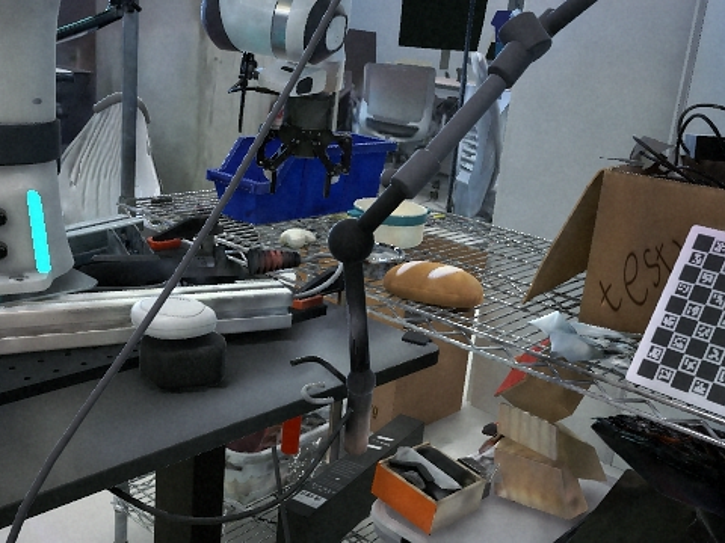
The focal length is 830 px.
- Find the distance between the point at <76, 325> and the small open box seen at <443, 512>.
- About 76 centimetres apart.
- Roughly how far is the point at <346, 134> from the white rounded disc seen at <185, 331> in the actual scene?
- The distance is about 63 centimetres.
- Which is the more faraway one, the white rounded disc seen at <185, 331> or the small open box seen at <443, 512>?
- The small open box is more distant.
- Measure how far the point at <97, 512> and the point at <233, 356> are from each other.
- Somewhere around 119 centimetres.
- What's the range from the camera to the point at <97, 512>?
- About 181 centimetres from the camera.
